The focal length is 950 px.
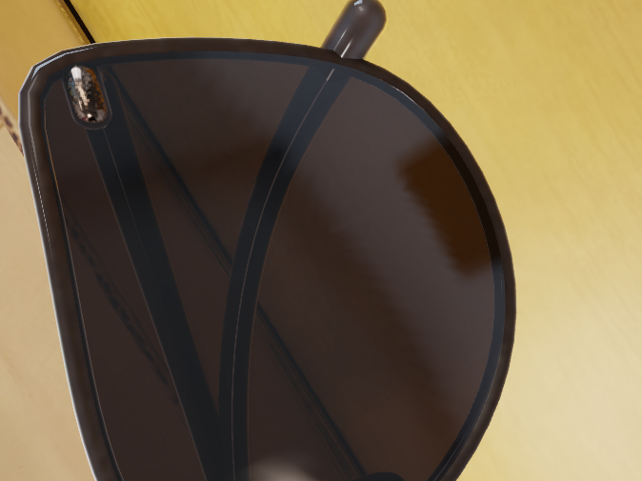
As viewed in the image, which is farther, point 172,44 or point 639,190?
point 639,190

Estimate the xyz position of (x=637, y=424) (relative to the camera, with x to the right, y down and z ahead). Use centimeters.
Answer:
(8.5, 4.9, 25.4)

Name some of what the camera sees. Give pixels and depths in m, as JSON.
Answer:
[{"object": "black sunglasses", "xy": [325, 366], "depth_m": 0.105}]

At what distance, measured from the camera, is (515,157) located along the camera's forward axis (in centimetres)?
25.2

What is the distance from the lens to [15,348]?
0.933 feet

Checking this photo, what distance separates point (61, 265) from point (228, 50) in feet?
0.102

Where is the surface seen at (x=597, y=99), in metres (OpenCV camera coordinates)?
(0.070, -0.036, 0.246)

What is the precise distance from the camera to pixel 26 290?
281mm

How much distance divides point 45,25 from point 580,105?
0.460 ft

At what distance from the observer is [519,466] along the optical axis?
10.37 inches

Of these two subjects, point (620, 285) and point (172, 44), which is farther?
point (620, 285)

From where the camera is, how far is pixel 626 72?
0.243m

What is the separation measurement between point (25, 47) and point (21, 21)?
0.013 meters

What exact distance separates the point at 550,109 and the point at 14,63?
0.132m

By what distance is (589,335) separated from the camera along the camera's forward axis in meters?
0.254

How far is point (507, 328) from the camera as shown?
11.3 cm

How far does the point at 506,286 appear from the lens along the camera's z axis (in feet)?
0.375
